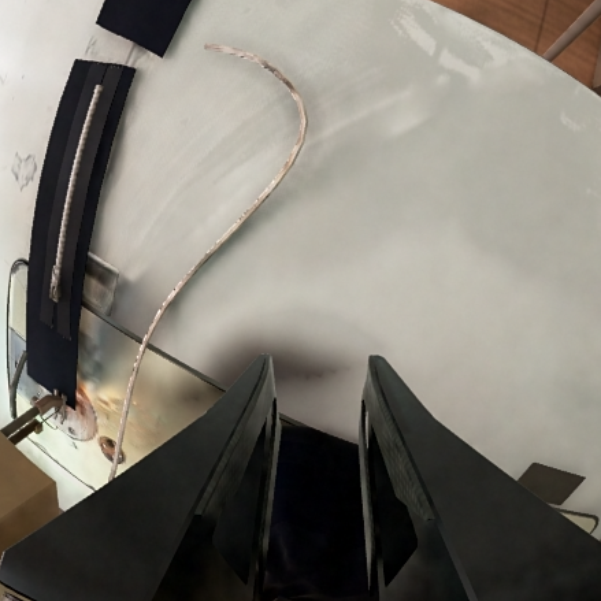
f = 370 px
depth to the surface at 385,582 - 6.6 centimeters
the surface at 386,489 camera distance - 8.0 centimeters
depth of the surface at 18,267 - 21.5 centimeters
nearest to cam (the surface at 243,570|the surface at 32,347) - The surface at 243,570
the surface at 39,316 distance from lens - 22.0 centimeters
